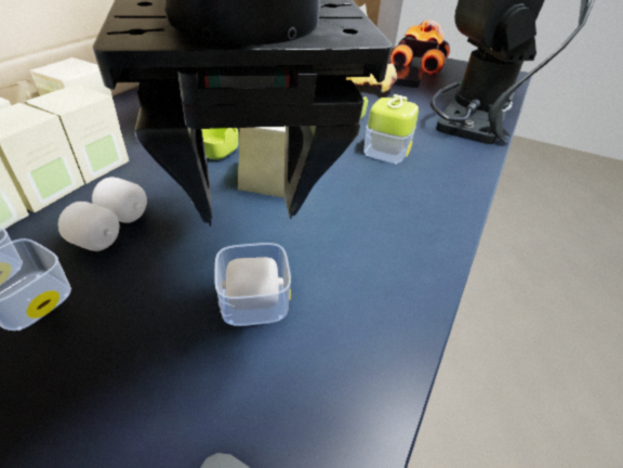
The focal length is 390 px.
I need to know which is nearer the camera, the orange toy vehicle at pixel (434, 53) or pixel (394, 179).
pixel (394, 179)

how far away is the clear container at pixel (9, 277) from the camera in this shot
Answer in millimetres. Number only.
259

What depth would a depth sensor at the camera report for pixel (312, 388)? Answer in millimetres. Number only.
220

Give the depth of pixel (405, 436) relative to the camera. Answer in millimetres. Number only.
204

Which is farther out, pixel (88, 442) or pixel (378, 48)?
pixel (88, 442)

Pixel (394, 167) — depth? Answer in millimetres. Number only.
411

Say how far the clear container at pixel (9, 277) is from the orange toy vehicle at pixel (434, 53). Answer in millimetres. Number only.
619

